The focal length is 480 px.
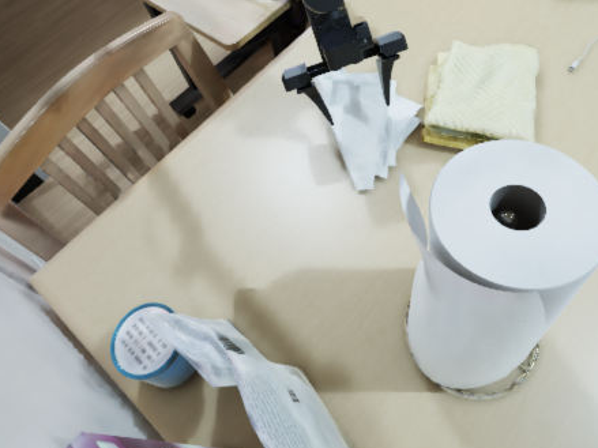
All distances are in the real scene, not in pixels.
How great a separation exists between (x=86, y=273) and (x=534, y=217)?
63.6 centimetres

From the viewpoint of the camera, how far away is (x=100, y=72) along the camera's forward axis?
830 mm

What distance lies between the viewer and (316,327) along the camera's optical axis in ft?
2.11

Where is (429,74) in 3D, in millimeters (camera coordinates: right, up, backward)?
(230, 262, -802)

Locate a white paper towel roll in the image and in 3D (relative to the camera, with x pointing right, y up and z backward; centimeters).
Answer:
(480, 309), at (14.3, -6.7, -37.3)

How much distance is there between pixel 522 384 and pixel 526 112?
0.39 meters

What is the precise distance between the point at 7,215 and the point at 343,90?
1.891ft

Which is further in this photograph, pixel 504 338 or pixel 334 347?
pixel 334 347

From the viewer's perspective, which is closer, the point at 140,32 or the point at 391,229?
the point at 391,229

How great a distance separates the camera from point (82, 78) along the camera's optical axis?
0.81 meters

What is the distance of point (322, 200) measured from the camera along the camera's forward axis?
2.399 feet

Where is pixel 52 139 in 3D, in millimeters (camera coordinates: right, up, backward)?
(-407, 142, -814)

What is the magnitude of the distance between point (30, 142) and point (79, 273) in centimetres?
22.9

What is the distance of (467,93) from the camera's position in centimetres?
72.7

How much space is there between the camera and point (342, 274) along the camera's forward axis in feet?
2.20

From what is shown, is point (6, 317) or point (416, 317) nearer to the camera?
point (416, 317)

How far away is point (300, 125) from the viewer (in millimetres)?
807

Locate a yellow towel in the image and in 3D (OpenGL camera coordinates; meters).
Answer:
(484, 76), at (0.300, 0.237, -0.734)

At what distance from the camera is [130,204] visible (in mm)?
795
